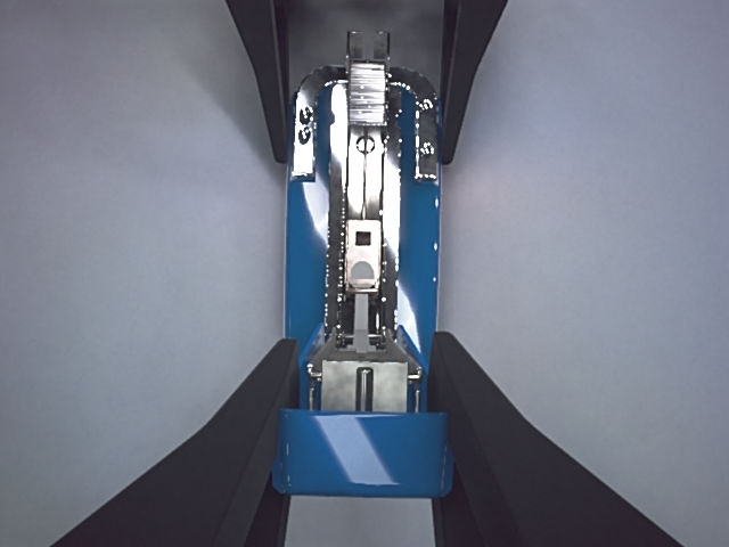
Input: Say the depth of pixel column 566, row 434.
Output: around 21.7 cm
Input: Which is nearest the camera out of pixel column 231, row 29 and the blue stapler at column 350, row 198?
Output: the blue stapler at column 350, row 198
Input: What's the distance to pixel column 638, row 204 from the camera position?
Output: around 24.5 cm
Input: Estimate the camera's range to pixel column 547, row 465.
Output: around 6.8 cm
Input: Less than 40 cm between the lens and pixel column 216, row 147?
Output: yes
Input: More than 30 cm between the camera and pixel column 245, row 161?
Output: no
